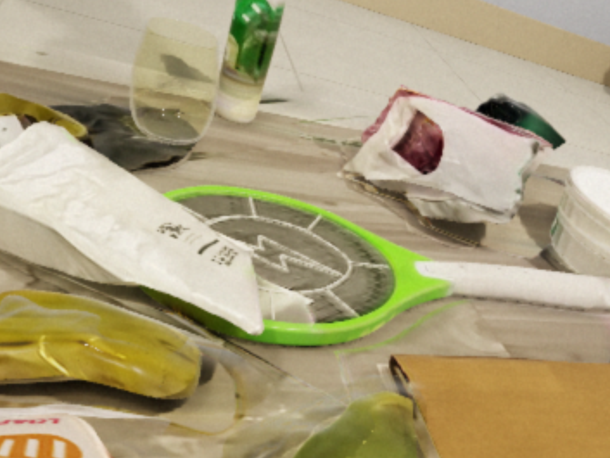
How wide must the gripper open to fit around the clear drinking glass seen at (178, 61)?
[1] 8.2 cm
[2] 15.1 cm
Answer: 1
How long is the clear drinking glass seen at (178, 61) at its longest point?
[1] 12.3 cm
[2] 6.2 cm
Answer: 1
Between the clear drinking glass seen at (178, 61) and the white elongated packaging seen at (31, 175), what's the distance?
[1] 40.3 cm
[2] 22.1 cm
Answer: 2
checking depth order, the clear drinking glass seen at (178, 61) or the white elongated packaging seen at (31, 175) nearer the camera?
[1] the clear drinking glass
[2] the white elongated packaging
Answer: 2
